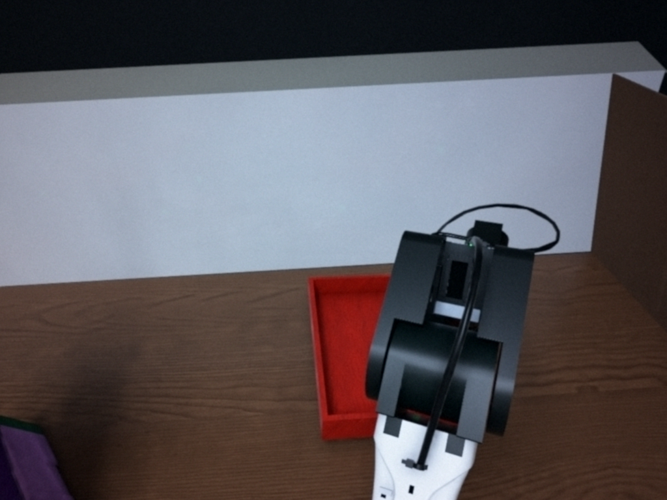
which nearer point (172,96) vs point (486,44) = Point (172,96)
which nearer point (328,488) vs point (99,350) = Point (328,488)
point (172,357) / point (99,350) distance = 13.2 cm
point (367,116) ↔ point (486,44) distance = 78.9 cm
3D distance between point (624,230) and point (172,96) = 81.4 cm
